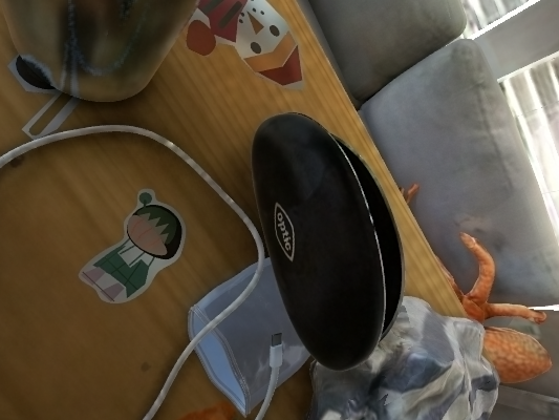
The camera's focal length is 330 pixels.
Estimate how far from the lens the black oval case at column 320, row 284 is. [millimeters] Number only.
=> 173
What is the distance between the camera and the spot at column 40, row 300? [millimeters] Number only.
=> 169
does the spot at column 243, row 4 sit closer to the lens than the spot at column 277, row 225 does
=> nope
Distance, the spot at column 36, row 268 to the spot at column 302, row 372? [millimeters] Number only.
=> 176
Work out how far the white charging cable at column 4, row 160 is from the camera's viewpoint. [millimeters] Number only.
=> 166
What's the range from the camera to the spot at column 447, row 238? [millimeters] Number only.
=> 1057
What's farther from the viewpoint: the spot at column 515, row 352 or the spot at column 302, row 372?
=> spot at column 515, row 352
